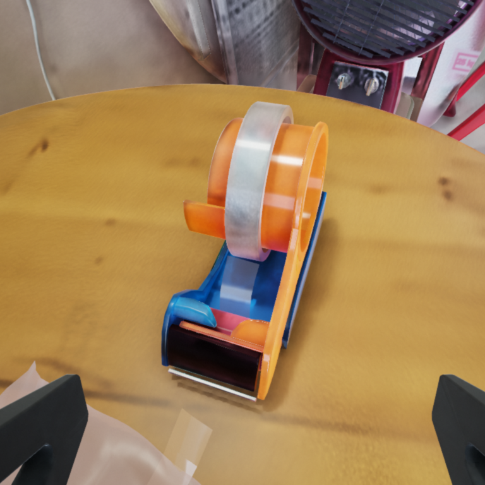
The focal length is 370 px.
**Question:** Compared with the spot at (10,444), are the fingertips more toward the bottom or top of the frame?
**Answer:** top

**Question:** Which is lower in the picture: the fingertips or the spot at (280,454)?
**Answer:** the spot at (280,454)

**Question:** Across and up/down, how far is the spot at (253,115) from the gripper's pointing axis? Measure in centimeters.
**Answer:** 0.5 centimetres left, then 5.8 centimetres up

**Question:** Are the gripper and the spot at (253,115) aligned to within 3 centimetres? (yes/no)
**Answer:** no

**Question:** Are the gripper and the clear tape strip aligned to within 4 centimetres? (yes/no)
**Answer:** no

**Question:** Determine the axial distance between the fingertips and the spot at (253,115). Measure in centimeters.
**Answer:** about 12.6 centimetres

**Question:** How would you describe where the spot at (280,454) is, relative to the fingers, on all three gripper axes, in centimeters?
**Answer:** 0.9 centimetres right, then 10.2 centimetres down, then 6.5 centimetres forward

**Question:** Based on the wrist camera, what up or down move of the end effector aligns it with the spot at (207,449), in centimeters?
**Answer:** 10.2 centimetres down

